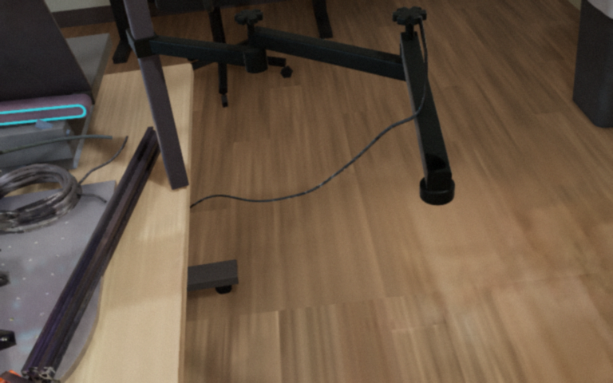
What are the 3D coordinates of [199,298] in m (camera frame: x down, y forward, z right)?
(0.319, 1.919, -0.319)

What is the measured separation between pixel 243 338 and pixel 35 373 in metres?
1.05

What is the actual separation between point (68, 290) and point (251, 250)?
123.0 centimetres

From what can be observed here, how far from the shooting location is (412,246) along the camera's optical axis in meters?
2.01

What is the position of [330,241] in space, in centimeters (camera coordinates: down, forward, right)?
(16.0, 207.3, 7.8)

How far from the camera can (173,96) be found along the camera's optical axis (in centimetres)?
138.1

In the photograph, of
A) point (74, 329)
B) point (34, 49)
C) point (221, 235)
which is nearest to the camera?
point (74, 329)

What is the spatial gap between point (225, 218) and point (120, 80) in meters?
0.84

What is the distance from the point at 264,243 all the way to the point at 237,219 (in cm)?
17.5

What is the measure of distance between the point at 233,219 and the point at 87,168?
1.07 meters

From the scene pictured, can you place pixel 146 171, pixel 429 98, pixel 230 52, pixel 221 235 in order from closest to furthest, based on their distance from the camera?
pixel 429 98 < pixel 230 52 < pixel 146 171 < pixel 221 235

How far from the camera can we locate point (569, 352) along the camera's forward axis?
163.1 cm

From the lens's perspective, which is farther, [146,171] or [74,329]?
[146,171]

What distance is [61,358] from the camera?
0.79 m

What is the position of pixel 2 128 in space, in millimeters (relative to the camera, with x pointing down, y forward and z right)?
(-110, 1114, -524)

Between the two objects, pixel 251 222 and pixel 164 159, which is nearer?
pixel 164 159

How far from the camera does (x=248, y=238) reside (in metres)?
2.12

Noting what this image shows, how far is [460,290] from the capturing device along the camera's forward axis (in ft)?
6.05

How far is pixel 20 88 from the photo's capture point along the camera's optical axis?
1099 millimetres

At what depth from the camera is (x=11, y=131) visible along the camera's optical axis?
3.615 ft

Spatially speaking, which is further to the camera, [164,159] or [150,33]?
[164,159]

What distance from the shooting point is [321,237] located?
2094 millimetres

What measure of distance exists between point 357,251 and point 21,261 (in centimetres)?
121.7
